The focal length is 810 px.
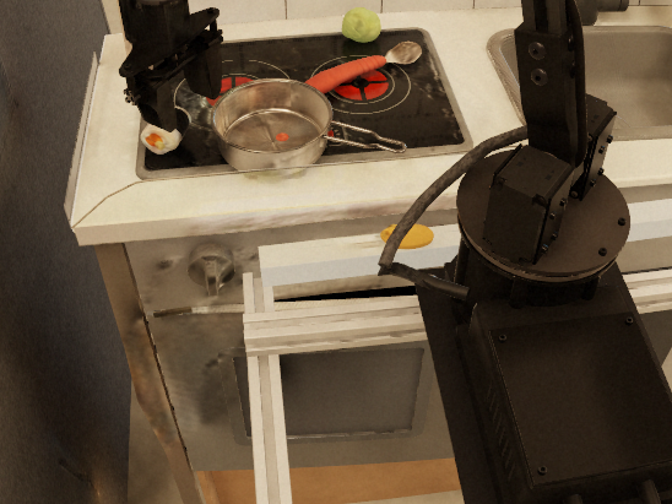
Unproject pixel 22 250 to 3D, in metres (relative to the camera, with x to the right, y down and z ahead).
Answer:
(-0.356, 0.000, 0.868)

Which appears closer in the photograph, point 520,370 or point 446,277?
point 520,370

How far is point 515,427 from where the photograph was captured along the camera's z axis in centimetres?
38.0

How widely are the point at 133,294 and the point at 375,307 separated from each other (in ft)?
0.871

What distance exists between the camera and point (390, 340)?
1.650ft

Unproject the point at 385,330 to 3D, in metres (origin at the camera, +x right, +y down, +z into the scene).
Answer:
(0.031, 0.048, 0.494)

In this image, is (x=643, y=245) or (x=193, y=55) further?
(x=643, y=245)

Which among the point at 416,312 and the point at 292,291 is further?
the point at 292,291

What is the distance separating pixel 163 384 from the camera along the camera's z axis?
0.787 m

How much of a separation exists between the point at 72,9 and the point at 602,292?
1.029 m

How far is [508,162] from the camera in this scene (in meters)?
0.392

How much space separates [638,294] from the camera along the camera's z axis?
0.506 meters

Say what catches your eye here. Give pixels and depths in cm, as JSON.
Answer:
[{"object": "silver metal saucepan", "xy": [255, 101], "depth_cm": 67.8}, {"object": "spoon", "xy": [404, 48], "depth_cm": 75.0}]

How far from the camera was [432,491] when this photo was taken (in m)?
1.166

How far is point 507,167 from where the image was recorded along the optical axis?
386 mm

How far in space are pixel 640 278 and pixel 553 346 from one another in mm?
140

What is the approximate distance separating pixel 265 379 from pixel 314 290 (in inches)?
8.47

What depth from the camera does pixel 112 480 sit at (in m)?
1.091
